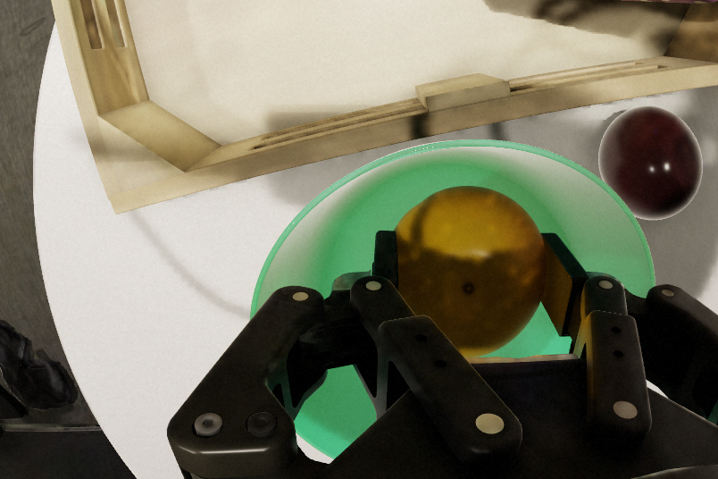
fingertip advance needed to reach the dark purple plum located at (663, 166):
0.015 meters.
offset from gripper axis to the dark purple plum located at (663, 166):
Right: 0.088 meters, up: 0.031 meters.
